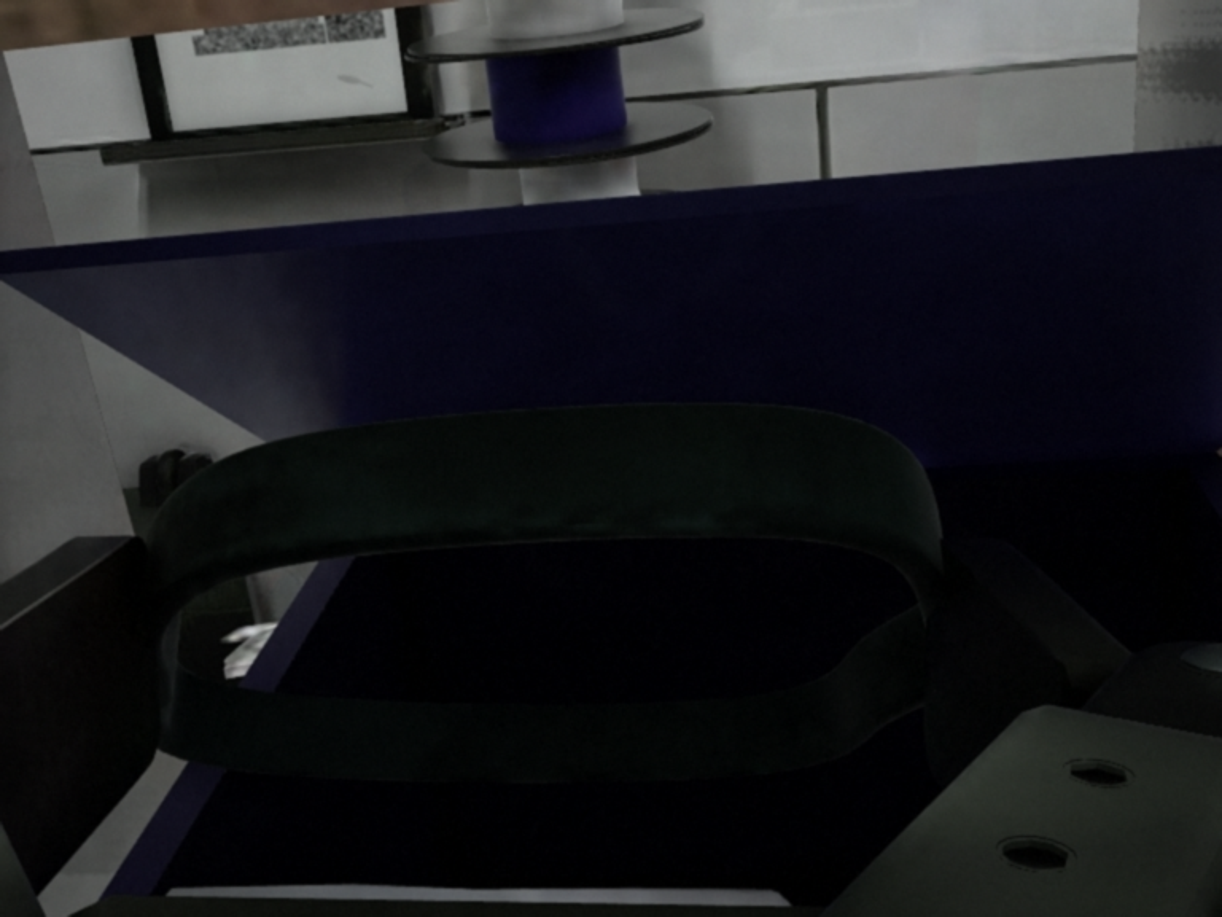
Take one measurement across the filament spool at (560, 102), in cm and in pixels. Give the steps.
Real span ≈ 7.2 cm
Opposite edges: (555, 47), (567, 160)
Span in pixels = √((567 − 555)² + (160 − 47)²) = 114 px
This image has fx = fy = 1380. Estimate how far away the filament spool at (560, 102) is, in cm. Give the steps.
Depth = focal length × real span / span in pixels = 1380 × 7.2 / 114 = 87.2 cm
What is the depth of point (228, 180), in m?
1.268
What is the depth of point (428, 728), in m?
0.196
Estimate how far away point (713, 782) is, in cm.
31.0
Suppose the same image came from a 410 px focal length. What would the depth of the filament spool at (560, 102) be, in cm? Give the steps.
Depth = focal length × real span / span in pixels = 410 × 7.2 / 114 = 25.9 cm
